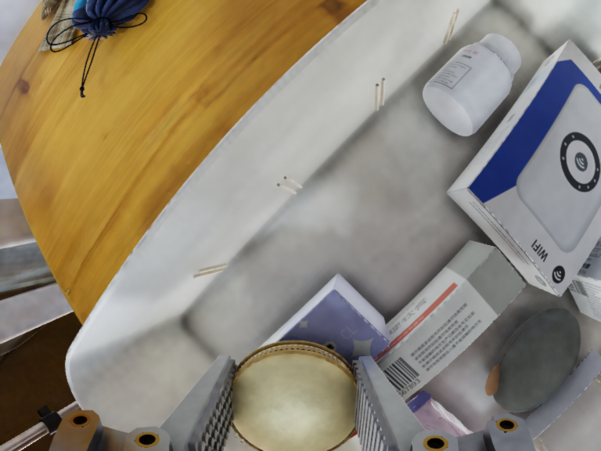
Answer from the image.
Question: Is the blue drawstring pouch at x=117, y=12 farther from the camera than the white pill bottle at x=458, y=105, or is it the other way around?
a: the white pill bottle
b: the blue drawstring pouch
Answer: b

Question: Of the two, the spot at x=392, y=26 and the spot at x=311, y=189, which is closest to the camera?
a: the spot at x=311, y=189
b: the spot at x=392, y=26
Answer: b

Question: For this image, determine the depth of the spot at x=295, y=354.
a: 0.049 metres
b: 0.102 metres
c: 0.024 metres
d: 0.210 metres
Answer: b

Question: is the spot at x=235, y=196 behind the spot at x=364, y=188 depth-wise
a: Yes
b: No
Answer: b

